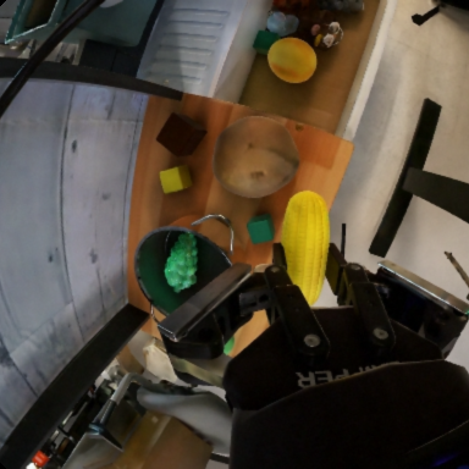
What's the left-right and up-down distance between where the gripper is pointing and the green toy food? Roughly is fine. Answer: left: 13 cm and down: 5 cm
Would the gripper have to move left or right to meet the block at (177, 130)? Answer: left
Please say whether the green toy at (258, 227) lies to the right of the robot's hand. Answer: nope
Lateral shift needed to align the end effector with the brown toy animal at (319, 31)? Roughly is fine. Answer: right: 4 cm
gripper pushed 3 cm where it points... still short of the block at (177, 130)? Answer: yep
